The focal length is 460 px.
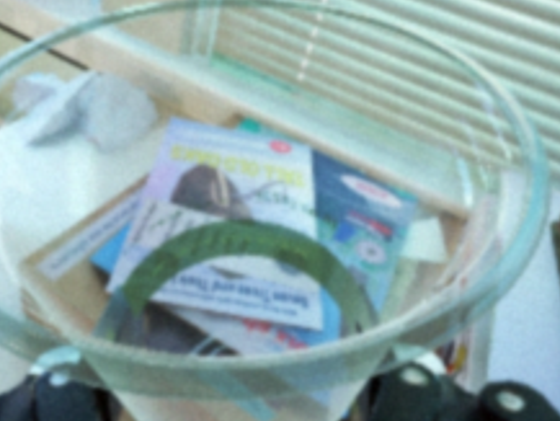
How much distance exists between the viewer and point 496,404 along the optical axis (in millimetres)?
105

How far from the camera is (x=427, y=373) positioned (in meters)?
0.11

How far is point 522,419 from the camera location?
10.1cm

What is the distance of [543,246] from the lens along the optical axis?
377 millimetres

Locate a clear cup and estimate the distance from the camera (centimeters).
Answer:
(130,213), 12.1 centimeters

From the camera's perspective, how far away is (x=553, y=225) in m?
0.40

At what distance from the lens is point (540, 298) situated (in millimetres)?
333
